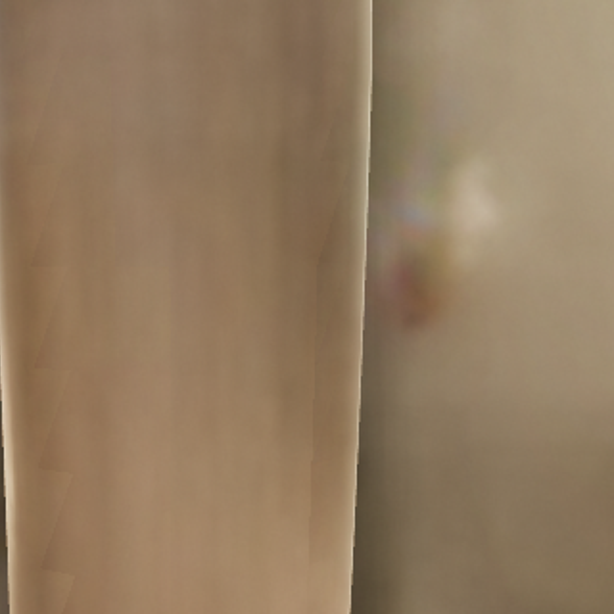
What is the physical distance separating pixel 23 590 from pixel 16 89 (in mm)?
39

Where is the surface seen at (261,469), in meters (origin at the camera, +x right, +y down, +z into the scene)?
(-0.003, 0.012, 0.095)

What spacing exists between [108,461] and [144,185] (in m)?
0.020

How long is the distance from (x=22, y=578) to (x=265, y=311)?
0.094ft

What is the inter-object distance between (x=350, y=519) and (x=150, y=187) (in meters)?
0.032

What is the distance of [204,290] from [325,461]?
17 millimetres

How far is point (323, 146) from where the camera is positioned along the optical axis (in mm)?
96

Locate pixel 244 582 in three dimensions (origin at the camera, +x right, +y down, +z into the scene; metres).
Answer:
(-0.005, 0.020, 0.095)

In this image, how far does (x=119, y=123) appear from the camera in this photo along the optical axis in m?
0.090

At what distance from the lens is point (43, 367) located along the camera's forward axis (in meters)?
0.095

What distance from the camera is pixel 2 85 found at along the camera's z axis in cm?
9.5

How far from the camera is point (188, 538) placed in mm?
94

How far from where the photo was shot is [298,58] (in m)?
0.093

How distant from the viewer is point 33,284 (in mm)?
95

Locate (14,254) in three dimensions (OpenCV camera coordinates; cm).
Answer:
(-2.2, -0.4, 9.6)

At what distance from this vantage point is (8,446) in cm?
10.1

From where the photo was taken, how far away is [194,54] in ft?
0.294

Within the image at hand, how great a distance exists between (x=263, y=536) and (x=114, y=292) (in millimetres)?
21
